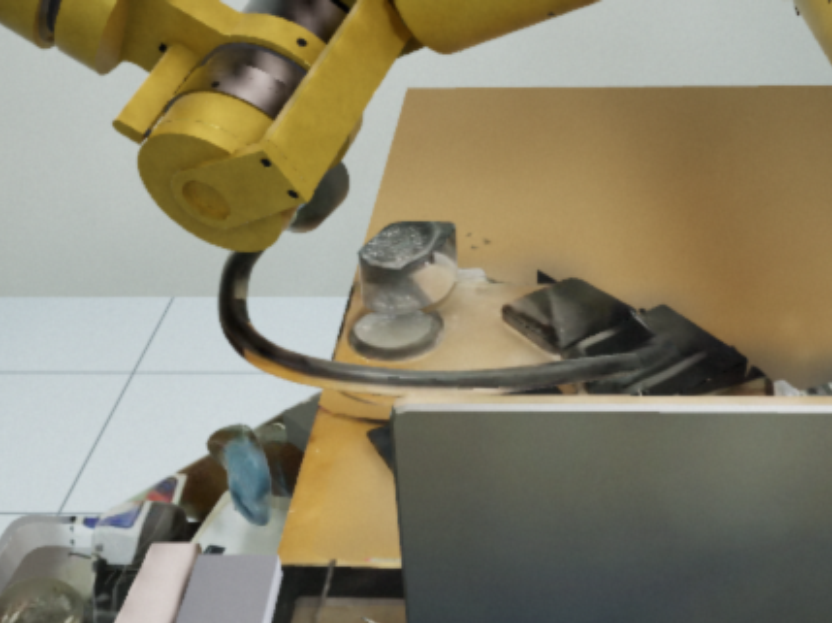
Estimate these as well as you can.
1. How much does the wrist need to advance for the fingertips to be even with the spot at pixel (503, 8)?
Approximately 41.4 centimetres
2. pointing line of jaws within 4.9 centimetres of the spot at pixel (503, 8)
No
